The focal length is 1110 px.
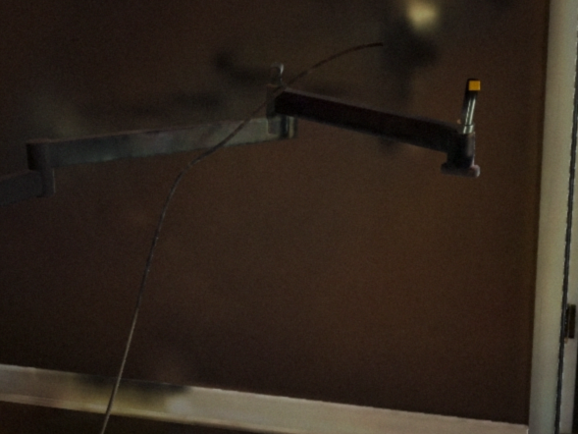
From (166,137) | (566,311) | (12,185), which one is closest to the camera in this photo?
(12,185)

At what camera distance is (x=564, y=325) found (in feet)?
8.802

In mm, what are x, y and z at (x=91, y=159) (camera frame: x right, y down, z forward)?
(-194, -56, 1088)

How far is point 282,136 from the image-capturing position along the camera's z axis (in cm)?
116.4

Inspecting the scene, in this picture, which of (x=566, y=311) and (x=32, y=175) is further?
(x=566, y=311)

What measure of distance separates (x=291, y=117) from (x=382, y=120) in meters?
0.153

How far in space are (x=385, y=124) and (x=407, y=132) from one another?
28 millimetres

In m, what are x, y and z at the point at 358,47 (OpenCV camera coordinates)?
(0.063, -0.152, 0.998)

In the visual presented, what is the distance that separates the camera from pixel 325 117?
42.94 inches

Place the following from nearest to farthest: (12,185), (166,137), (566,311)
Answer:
1. (12,185)
2. (166,137)
3. (566,311)

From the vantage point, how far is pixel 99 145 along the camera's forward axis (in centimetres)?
108.7

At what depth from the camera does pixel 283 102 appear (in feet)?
3.711

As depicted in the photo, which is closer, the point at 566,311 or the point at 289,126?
the point at 289,126

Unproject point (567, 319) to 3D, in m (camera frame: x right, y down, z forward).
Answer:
(0.676, 0.249, 2.687)

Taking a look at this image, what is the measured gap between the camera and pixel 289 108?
112.7cm

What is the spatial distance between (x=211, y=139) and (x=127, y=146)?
0.089m

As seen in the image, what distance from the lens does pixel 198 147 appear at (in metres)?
1.130

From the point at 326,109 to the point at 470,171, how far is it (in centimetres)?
17.6

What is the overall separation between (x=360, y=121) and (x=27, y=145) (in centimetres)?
32.0

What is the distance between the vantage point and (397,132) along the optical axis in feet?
3.361

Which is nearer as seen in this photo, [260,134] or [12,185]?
[12,185]

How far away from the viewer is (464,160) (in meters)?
0.977

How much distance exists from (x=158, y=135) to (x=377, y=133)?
223 mm
